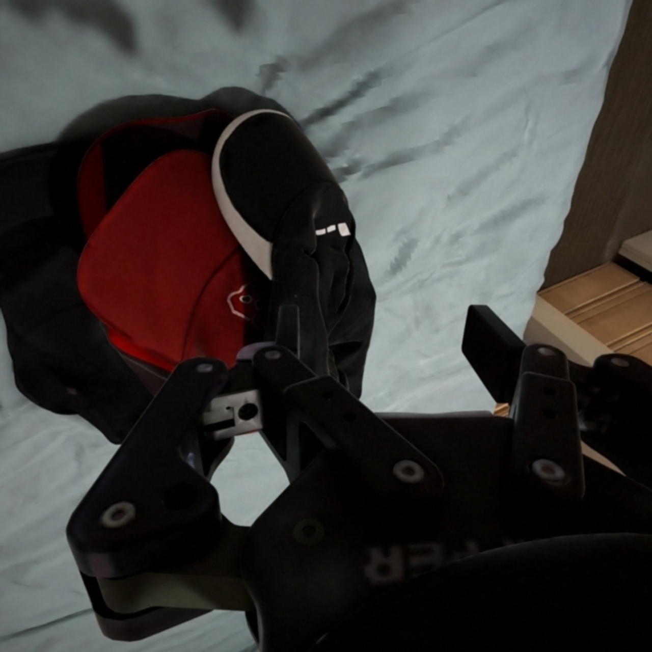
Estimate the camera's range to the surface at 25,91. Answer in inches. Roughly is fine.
About 10 inches from the camera.
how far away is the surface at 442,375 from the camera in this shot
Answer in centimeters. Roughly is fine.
The surface at 442,375 sits about 72 centimeters away.
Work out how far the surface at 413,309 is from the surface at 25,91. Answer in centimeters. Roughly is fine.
About 48 centimeters.
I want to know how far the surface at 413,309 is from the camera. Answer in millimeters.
Roughly 597 millimeters from the viewpoint.
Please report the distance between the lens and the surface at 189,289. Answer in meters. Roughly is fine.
Looks like 0.28 meters.
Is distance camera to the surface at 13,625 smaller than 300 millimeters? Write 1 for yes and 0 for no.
0
